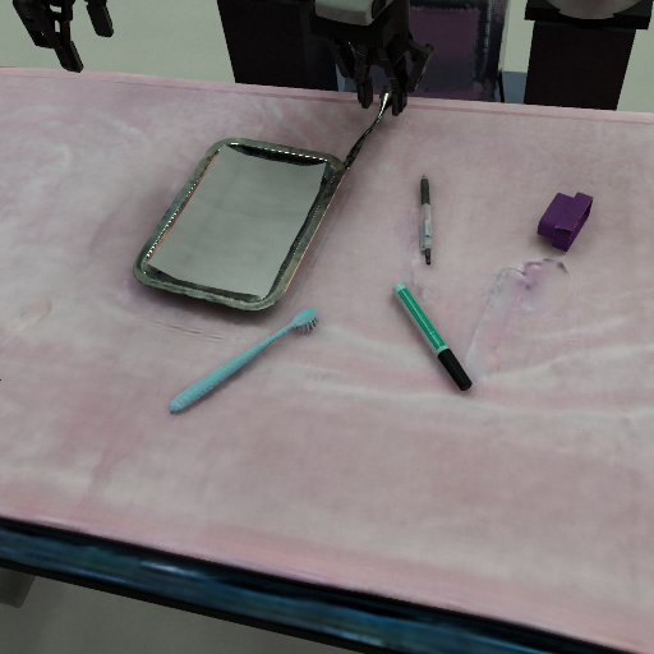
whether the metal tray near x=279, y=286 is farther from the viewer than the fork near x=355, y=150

nope

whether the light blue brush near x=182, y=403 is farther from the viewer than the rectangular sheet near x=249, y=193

nope

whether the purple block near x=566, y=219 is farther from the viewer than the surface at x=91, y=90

nope

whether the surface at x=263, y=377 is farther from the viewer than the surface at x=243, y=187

nope

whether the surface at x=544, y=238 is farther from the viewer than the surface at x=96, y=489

yep

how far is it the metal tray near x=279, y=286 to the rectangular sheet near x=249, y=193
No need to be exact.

roughly 0.17 meters

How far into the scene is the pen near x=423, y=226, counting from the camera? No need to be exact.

roughly 0.89 meters

